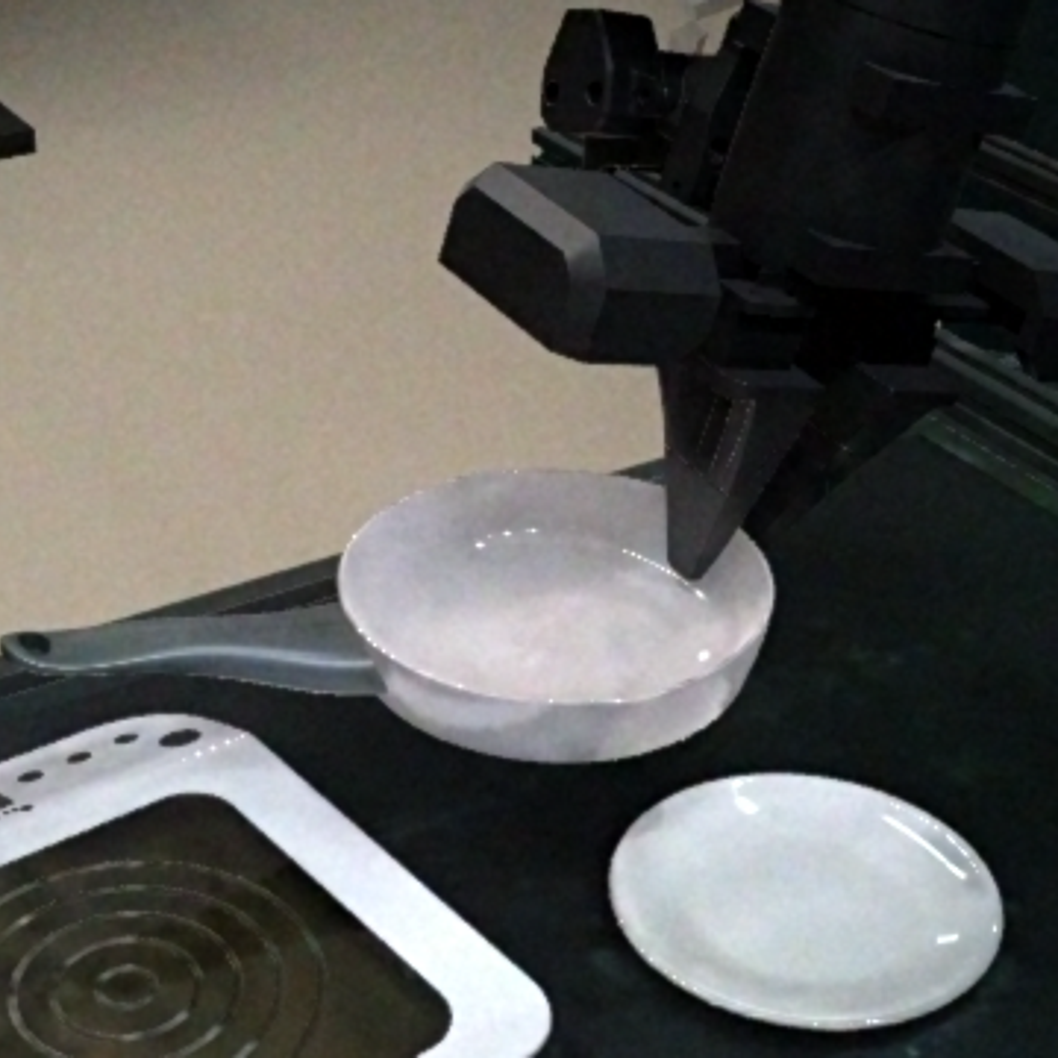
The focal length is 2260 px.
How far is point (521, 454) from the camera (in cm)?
238.7
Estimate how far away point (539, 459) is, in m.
2.376
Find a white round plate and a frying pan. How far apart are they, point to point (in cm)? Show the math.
White round plate: pixel (891, 947), depth ≈ 57.2 cm
Frying pan: pixel (477, 583), depth ≈ 60.7 cm
Offset in the image plane ≈ 13.8 cm
Depth offset = 60.7 - 57.2 = 3.5 cm
Distance = √(offset in the image plane² + depth offset²) = √(13.8² + 3.5²) = 14.2 cm
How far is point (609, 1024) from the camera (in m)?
0.551
